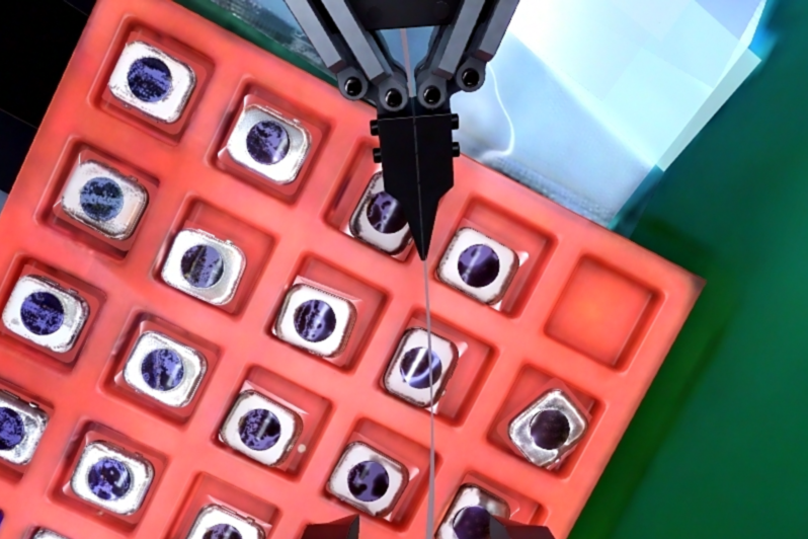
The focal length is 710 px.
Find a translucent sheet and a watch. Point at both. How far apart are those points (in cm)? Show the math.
Translucent sheet: pixel (678, 78), depth ≈ 44.8 cm
Watch: pixel (106, 461), depth ≈ 43.7 cm
Offset in the image plane ≈ 42.8 cm
Depth offset = 44.8 - 43.7 = 1.1 cm
Total distance = √(offset in the image plane² + depth offset²) = √(42.8² + 1.1²) = 42.8 cm
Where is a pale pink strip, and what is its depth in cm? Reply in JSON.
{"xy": [429, 526], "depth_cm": 29.8}
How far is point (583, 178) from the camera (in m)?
0.46
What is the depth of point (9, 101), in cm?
72.4
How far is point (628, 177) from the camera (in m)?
0.46
